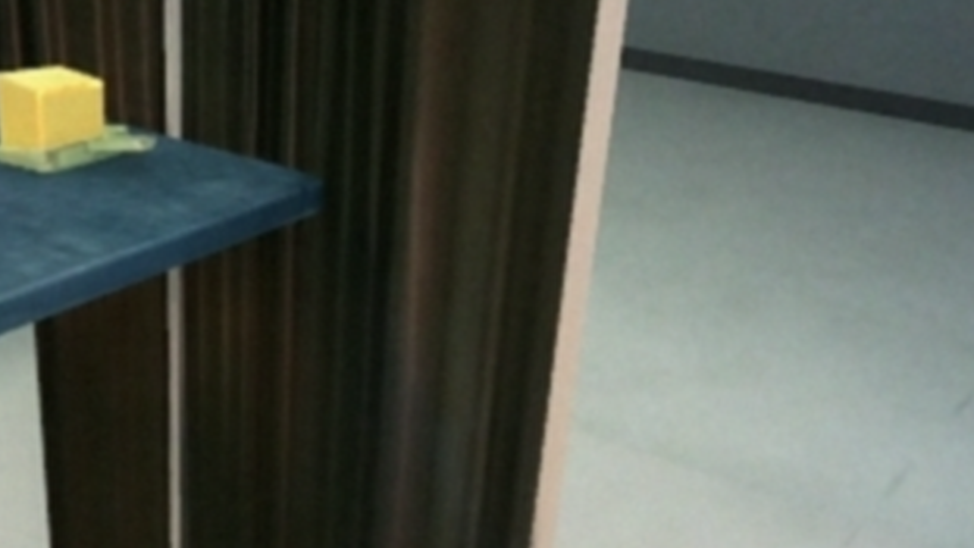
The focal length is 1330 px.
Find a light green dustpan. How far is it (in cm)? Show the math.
Pixel: (70, 155)
Edge pixels: (0, 159), (156, 138)
Size in the image = sqrt((156 - 0)^2 + (159 - 138)^2) = 157 px
True size ≈ 14.7 cm
Distance = focal length * true size / size in the image = 1330 * 14.7 / 157 = 124.5 cm
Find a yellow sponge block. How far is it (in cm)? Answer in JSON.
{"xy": [39, 104], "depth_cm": 117.6}
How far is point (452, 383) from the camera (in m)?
1.15
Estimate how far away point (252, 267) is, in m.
1.37
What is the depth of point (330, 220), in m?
1.24
